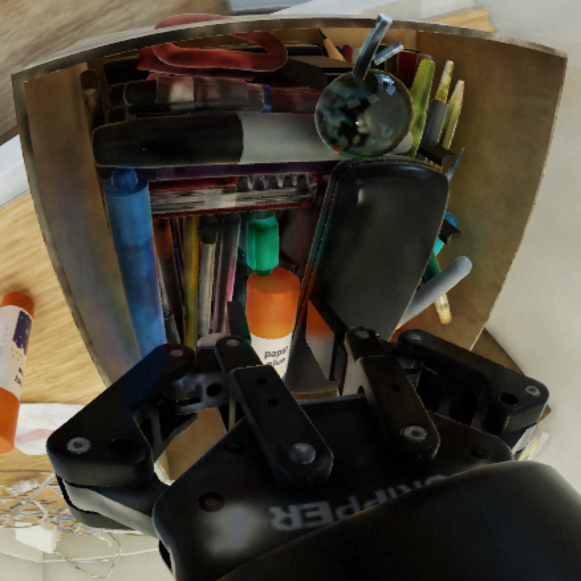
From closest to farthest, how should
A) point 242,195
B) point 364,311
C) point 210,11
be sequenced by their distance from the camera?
1. point 242,195
2. point 364,311
3. point 210,11

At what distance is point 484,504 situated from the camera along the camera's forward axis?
0.036 m

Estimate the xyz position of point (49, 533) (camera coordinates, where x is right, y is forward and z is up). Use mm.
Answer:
(-344, 415, -410)

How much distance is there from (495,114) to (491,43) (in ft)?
0.118

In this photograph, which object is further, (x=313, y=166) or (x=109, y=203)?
(x=313, y=166)

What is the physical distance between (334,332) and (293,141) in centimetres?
7.1

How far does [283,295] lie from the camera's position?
174 millimetres

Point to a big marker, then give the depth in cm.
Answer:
[169,141], 10.4 cm

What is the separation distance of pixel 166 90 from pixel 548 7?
23.5cm

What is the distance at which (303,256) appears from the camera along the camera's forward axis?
18.8 cm

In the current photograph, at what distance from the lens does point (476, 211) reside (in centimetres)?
19.1

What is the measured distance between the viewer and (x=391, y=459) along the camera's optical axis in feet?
0.243

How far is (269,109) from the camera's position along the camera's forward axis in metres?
0.120

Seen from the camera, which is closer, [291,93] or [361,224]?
[291,93]

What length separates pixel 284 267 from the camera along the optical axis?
21.4 centimetres

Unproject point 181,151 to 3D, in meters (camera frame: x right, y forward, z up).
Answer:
(-0.034, 0.108, 0.044)

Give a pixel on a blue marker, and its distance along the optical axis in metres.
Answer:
[133, 260], 0.128 metres

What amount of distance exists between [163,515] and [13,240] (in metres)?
0.192

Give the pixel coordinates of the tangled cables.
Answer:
(4, 515)

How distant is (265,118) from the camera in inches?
4.63
